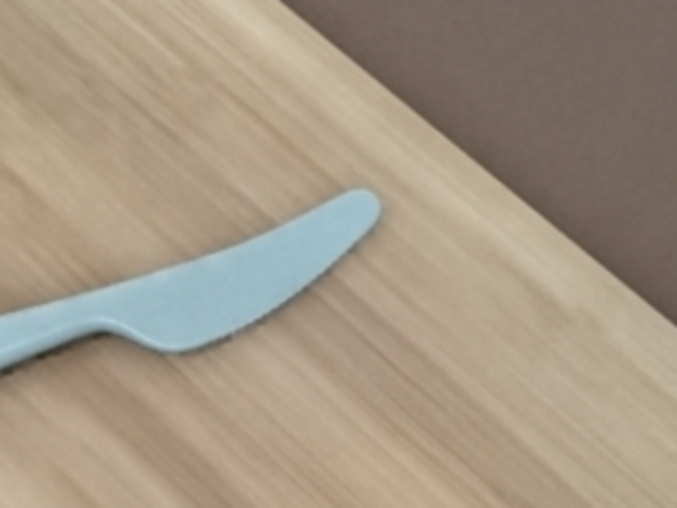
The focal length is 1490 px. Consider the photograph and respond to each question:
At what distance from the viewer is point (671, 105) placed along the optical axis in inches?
17.75

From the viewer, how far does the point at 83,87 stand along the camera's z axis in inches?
16.13

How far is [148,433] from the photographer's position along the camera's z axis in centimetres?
36.9

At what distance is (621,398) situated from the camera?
387 millimetres

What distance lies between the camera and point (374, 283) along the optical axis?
0.394 m

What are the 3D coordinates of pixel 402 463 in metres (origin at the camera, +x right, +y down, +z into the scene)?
(0.016, 0.052, 0.373)

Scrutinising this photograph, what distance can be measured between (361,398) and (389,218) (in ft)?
0.171

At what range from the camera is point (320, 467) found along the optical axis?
37.0 cm

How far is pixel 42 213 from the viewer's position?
0.392 metres

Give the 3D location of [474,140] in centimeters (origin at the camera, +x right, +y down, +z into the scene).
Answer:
(3.9, -3.3, 43.9)

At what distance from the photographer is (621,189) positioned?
1.433 feet

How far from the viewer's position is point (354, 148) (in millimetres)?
411

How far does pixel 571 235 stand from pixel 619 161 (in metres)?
0.029

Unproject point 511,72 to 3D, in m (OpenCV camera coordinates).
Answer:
(0.051, -0.053, 0.450)
